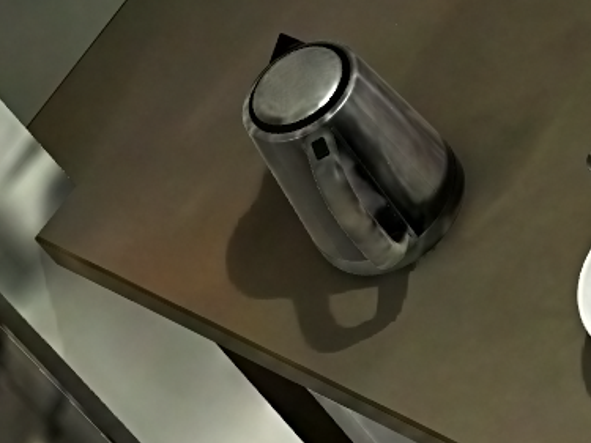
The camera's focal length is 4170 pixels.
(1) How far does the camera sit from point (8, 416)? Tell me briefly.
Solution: The camera is separated from point (8, 416) by 3.70 m.
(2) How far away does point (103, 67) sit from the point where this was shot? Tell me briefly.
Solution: Relative to the camera, point (103, 67) sits at a depth of 3.81 m.
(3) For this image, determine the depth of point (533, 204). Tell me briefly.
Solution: From where the picture was taken, point (533, 204) is about 3.47 m away.
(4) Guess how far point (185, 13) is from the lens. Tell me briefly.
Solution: The distance between the lens and point (185, 13) is 3.80 m.
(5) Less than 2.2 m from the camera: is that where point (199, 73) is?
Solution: No
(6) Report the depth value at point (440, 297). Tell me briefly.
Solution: Point (440, 297) appears at a camera distance of 3.46 m.
